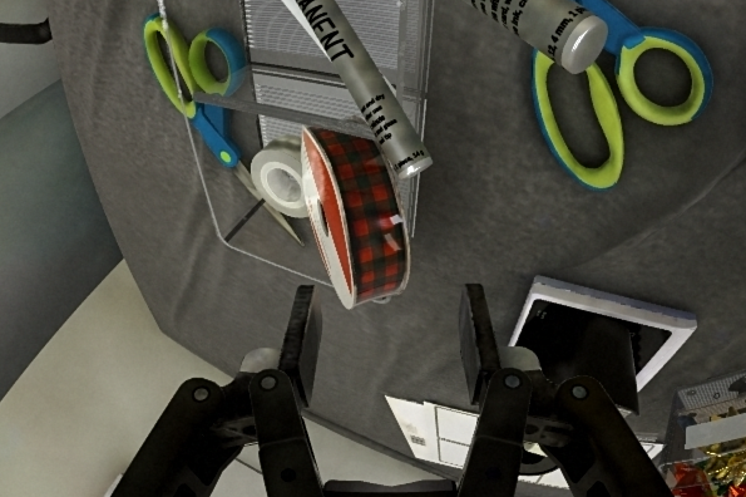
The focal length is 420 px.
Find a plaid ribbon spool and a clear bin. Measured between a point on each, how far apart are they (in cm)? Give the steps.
Plaid ribbon spool: pixel (367, 187), depth ≈ 17.8 cm
Clear bin: pixel (744, 419), depth ≈ 20.0 cm
Difference in the image plane ≈ 31.1 cm
Depth difference = 20.0 - 17.8 = 2.2 cm
Total distance = √(difference in the image plane² + depth difference²) = √(31.1² + 2.2²) = 31.2 cm
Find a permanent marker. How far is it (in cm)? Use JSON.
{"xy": [324, 10], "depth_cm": 15.4}
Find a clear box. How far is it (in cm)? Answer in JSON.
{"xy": [720, 472], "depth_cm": 18.6}
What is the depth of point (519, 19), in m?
0.08
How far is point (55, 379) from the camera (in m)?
0.58
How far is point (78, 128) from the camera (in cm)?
38.5
